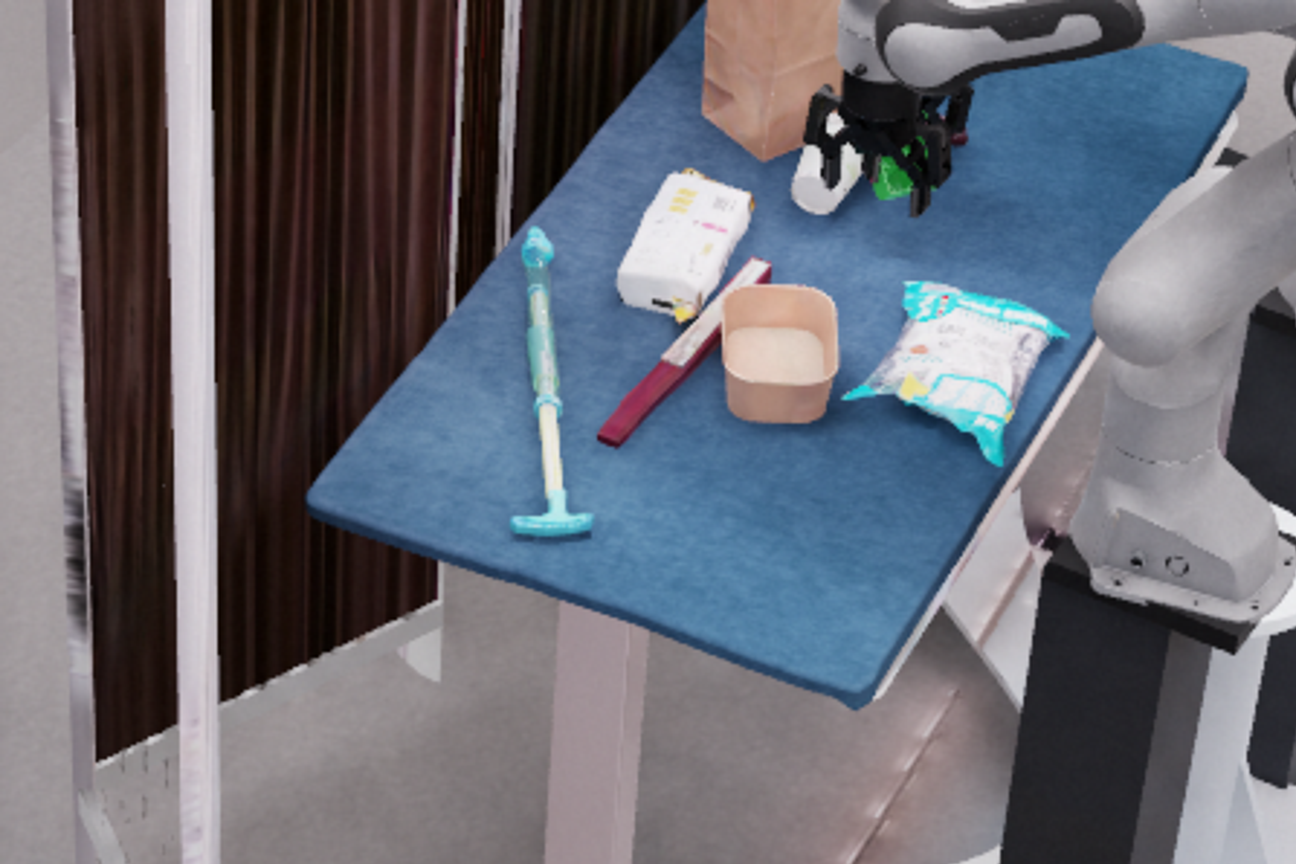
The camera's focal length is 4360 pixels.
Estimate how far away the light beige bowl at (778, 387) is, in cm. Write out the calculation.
Actual span ≈ 12.2 cm
Edges: (722, 353), (837, 353)
Span in pixels = 837 - 722 = 115 px
Depth = focal length × actual span / span in pixels = 4360 × 12.2 / 115 = 462.5 cm
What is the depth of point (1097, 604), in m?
4.232
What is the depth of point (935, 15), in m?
3.887
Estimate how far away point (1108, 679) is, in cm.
427.7
